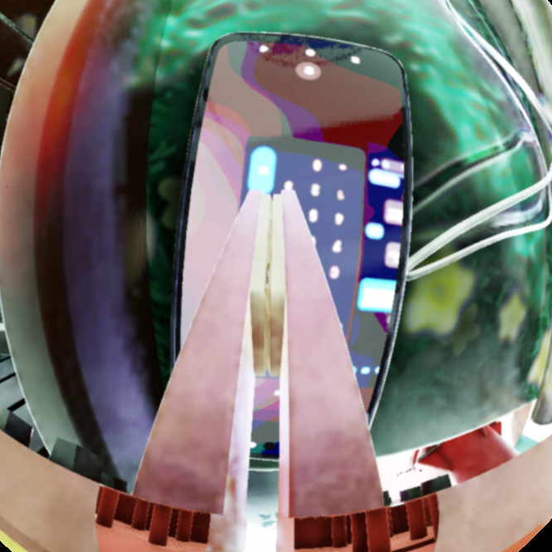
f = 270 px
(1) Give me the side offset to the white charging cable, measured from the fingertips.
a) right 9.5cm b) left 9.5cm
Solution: a
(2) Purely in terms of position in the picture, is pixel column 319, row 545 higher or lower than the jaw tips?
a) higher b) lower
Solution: b
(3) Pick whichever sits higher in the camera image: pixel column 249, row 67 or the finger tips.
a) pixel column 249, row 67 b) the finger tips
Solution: a
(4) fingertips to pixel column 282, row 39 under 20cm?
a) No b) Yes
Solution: b
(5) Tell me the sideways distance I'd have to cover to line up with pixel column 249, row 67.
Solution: Left 0.9cm
